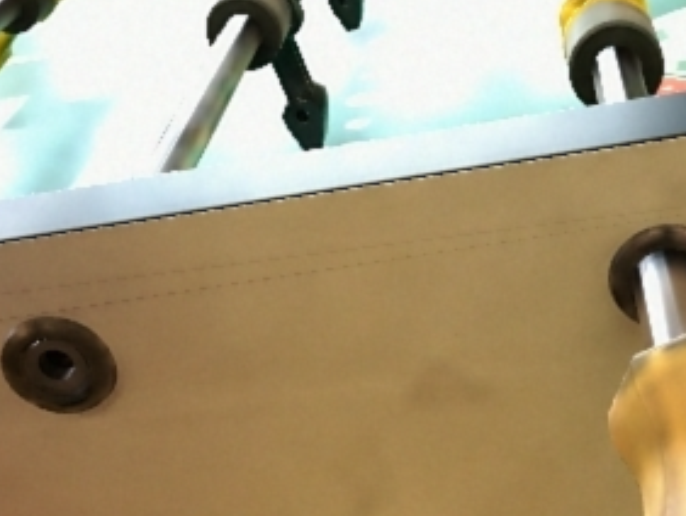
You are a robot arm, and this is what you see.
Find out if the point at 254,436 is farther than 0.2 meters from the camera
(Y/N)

Y.

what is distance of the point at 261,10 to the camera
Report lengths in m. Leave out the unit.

0.524

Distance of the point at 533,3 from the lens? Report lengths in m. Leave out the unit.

0.741

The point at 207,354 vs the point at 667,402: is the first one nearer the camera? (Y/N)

N.

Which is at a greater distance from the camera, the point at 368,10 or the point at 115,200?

point at 368,10

